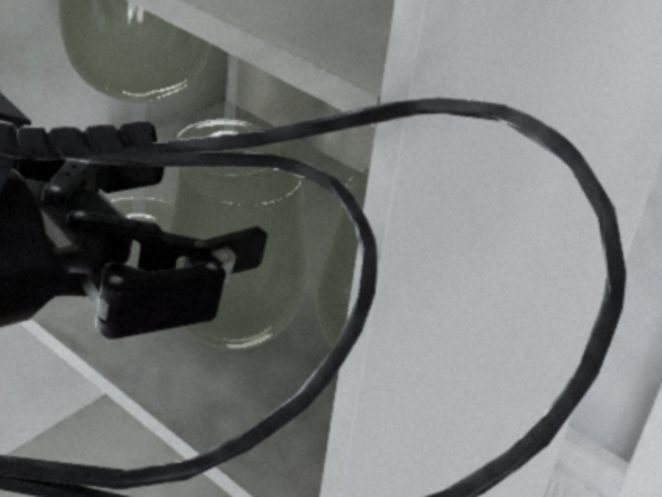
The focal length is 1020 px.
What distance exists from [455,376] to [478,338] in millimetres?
22

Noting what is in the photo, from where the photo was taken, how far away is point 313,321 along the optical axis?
63.2 centimetres

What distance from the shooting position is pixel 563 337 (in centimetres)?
62.8

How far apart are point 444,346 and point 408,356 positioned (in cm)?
3.4

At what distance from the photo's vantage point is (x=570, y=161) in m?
0.278

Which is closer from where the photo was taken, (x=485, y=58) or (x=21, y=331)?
(x=485, y=58)

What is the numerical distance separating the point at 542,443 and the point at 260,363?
1.226 ft

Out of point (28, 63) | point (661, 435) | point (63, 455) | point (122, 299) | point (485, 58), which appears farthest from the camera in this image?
point (63, 455)

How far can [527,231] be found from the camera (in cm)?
49.2

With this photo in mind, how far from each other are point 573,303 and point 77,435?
0.460 metres

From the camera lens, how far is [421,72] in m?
0.342

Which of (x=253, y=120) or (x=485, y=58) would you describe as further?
(x=253, y=120)

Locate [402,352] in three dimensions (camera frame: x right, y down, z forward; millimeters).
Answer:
(31, 45, 442)

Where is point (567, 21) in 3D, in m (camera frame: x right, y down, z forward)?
(0.097, -0.093, 0.415)

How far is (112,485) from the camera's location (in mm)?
251

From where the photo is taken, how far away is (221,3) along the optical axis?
40.2cm

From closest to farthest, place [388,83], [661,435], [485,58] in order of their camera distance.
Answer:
[388,83], [485,58], [661,435]

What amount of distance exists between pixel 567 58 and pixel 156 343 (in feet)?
0.976

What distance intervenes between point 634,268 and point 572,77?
0.282m

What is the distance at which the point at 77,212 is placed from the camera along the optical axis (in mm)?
477

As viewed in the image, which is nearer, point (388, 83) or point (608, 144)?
point (388, 83)

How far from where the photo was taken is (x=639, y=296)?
27.61 inches

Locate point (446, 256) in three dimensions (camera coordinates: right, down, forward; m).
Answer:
(0.049, 0.003, 0.430)
